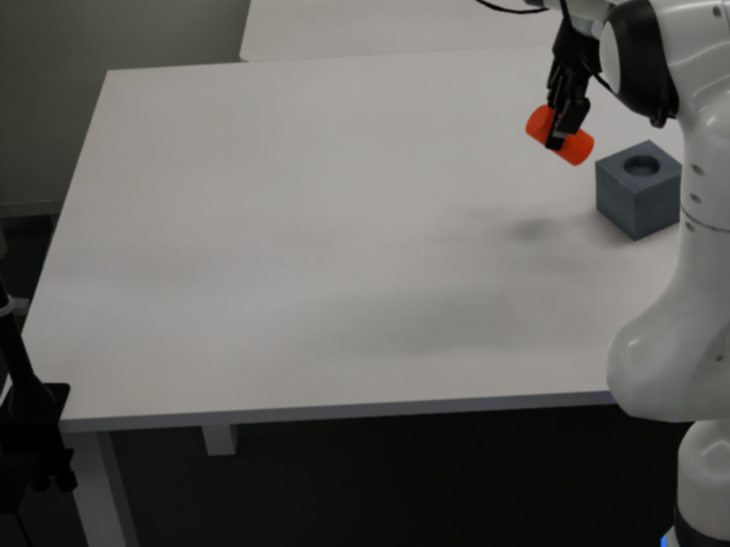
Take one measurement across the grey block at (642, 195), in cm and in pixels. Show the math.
True span ≈ 11.9 cm
Edges: (624, 150), (657, 231)
Span in the image = √((657 - 624)² + (231 - 150)²) = 87 px
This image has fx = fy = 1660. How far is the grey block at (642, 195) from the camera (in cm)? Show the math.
Depth = focal length × true span / span in the image = 1660 × 11.9 / 87 = 227.1 cm
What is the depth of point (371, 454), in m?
2.96
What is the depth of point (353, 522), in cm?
283.5
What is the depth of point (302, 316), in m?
2.10
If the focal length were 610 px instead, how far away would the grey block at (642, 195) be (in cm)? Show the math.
Depth = focal length × true span / span in the image = 610 × 11.9 / 87 = 83.4 cm
